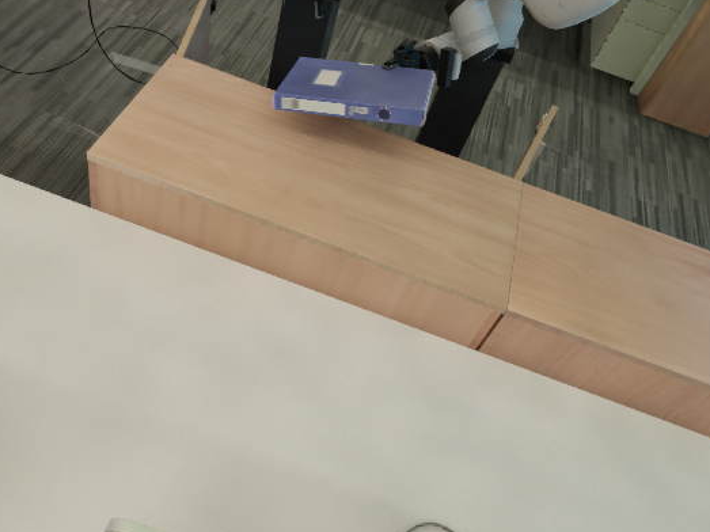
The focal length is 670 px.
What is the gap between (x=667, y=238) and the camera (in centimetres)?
163.3

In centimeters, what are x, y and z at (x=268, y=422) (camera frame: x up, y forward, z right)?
(-28.9, 121.8, -16.1)

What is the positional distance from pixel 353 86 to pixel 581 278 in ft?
2.111

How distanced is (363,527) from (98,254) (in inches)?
29.67

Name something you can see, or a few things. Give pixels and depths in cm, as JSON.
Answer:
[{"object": "blue folder", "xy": [349, 88], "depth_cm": 147.1}, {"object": "cabinet door", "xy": [197, 37], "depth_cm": 181.2}]

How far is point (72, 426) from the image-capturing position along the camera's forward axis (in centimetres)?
111.6

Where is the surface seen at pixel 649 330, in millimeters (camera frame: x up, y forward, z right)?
(-134, 1413, 603)

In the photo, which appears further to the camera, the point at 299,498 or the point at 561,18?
the point at 561,18

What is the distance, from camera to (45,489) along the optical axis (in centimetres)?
103.9

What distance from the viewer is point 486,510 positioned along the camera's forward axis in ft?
4.001

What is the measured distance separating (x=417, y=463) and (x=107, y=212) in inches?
32.92

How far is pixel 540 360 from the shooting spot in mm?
1429

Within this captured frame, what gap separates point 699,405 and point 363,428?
0.703 meters

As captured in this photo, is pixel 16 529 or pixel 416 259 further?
pixel 416 259

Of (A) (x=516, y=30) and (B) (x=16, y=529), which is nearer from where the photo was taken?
(B) (x=16, y=529)

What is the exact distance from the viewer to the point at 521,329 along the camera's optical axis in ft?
4.517

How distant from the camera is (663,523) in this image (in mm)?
1301

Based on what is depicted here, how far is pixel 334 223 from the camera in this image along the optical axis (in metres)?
1.380
